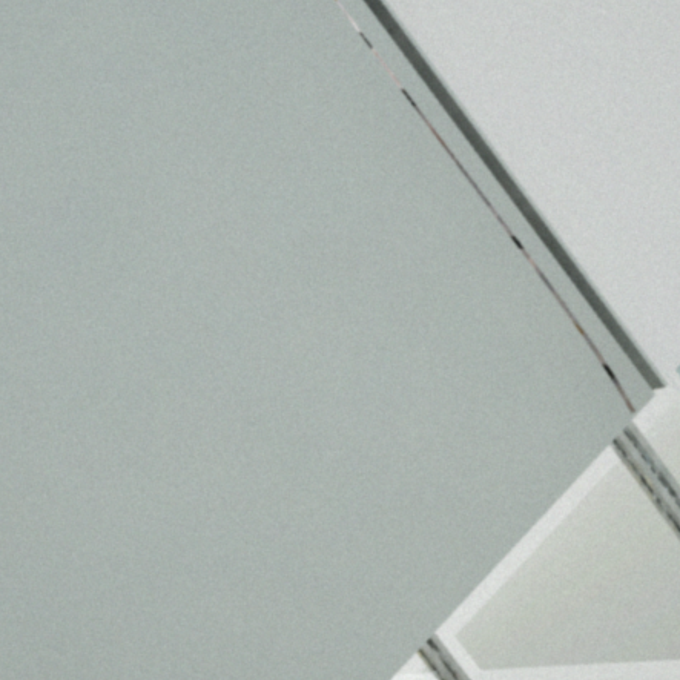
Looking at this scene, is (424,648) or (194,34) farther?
(424,648)

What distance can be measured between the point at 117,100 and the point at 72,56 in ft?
0.231

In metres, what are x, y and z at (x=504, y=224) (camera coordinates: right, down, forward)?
(0.194, -0.136, 3.754)

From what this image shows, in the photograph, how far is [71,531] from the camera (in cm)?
342.8

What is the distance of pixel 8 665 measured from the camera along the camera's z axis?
3.372m

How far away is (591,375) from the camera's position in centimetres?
379.9

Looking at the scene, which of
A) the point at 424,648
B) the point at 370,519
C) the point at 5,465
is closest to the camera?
the point at 5,465

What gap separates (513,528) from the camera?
12.195 ft

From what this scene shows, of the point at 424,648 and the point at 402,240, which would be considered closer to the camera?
the point at 402,240

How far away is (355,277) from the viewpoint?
3648mm

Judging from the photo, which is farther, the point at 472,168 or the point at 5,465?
the point at 472,168

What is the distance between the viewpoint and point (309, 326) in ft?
11.841

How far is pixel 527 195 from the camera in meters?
3.773

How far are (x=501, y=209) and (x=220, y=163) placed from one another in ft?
1.239

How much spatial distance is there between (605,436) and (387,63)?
1.704 feet

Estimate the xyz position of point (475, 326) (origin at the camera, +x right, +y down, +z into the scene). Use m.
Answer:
(0.158, -0.016, 3.723)

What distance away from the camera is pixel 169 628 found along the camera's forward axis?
3474mm

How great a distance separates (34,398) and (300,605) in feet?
1.289

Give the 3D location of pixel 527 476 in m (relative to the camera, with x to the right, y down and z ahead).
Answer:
(0.221, 0.161, 3.735)

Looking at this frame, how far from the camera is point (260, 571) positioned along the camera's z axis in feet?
11.612

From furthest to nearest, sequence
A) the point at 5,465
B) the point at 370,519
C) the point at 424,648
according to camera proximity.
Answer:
1. the point at 424,648
2. the point at 370,519
3. the point at 5,465

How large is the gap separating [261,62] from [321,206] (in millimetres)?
178

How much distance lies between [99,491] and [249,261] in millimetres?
326
